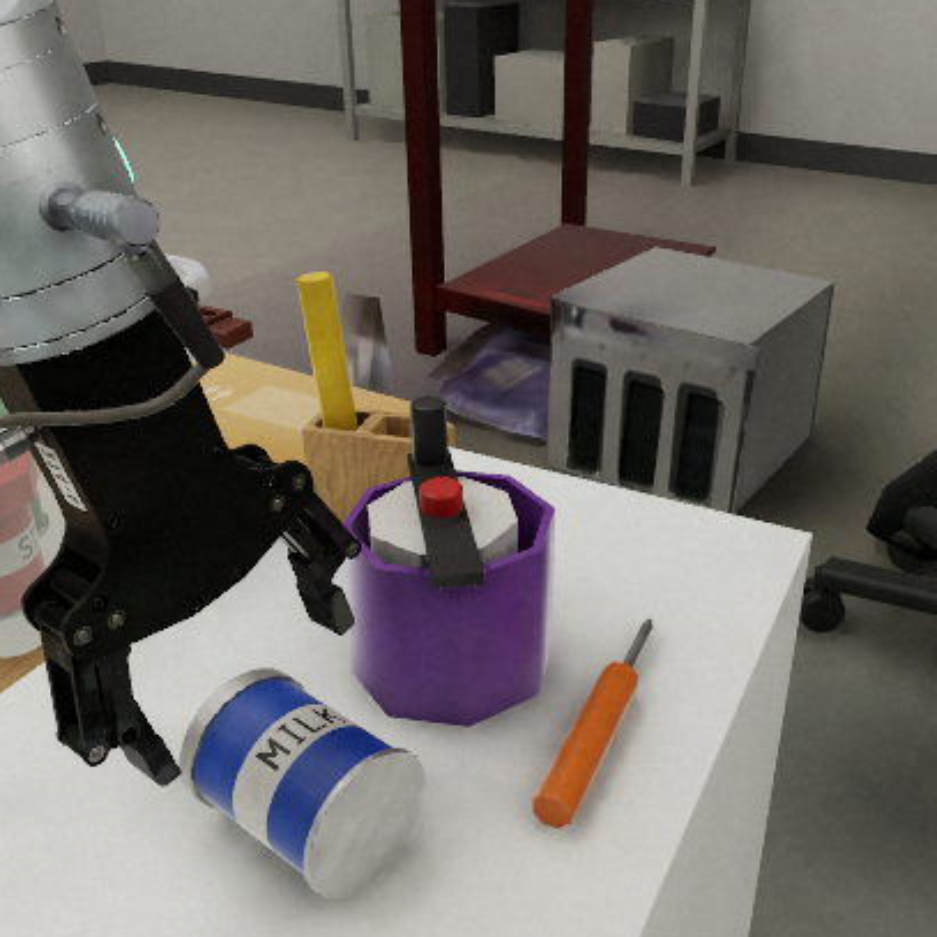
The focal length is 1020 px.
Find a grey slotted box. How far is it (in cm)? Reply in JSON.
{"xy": [703, 456], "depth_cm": 130.5}
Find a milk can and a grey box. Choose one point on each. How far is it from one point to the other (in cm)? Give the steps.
Milk can: pixel (256, 719), depth ≈ 36.1 cm
Grey box: pixel (758, 376), depth ≈ 126.4 cm
Difference in the image plane ≈ 37.9 cm
Depth difference = 126.4 - 36.1 = 90.3 cm
Straight-line distance = sqrt(difference in the image plane^2 + depth difference^2) = sqrt(37.9^2 + 90.3^2) = 97.9 cm
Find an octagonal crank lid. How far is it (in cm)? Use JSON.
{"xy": [454, 549], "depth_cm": 40.6}
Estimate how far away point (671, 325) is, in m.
1.244
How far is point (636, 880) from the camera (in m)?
0.368
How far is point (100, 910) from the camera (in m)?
0.349
